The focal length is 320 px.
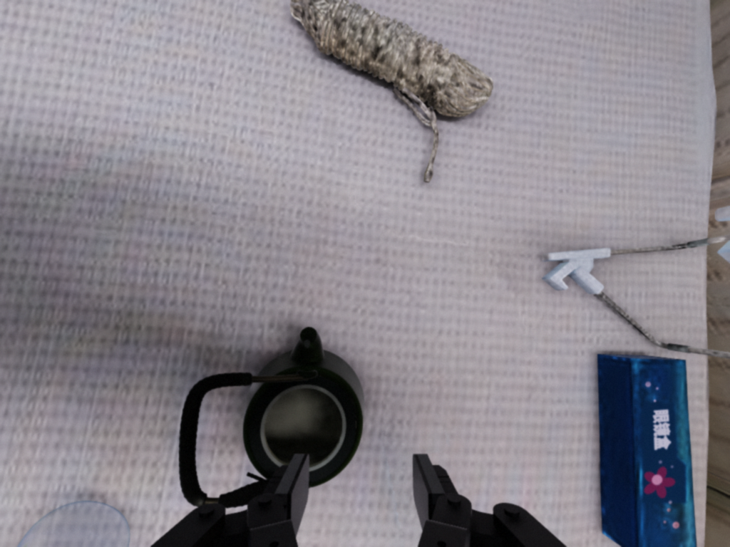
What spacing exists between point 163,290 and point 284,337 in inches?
4.26

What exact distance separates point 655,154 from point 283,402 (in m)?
0.469

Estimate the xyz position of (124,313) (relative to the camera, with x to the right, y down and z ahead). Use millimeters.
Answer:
(-199, 33, 266)

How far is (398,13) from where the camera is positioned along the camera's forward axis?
330 mm

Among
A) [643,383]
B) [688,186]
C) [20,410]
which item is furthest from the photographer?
[688,186]

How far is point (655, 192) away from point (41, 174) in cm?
59.4

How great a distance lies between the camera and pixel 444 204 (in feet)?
1.040

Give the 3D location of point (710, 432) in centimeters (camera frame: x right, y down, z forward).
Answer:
(50.7, 23.4, 47.4)

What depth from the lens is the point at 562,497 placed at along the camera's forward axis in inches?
11.99

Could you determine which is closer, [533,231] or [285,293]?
[285,293]

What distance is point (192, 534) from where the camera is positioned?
100 mm

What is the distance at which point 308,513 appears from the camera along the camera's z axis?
27.2 centimetres

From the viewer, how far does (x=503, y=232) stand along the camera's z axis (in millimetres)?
323

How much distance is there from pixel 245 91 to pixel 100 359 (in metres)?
0.263

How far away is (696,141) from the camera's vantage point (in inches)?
14.53

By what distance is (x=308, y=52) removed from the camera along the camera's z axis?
1.024 ft

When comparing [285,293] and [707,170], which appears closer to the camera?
[285,293]
